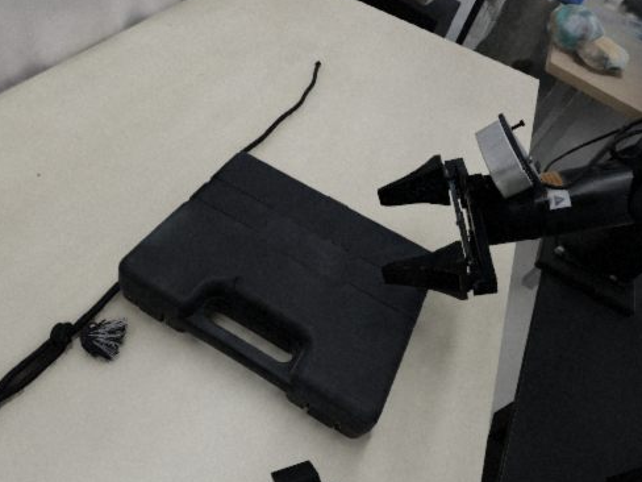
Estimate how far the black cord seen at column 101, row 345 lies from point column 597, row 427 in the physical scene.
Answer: 491 mm
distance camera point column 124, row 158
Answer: 557 mm
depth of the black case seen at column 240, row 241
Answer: 449 mm
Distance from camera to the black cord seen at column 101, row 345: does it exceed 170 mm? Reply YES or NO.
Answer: YES
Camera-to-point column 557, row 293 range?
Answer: 577 mm
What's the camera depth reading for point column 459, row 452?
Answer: 436 mm
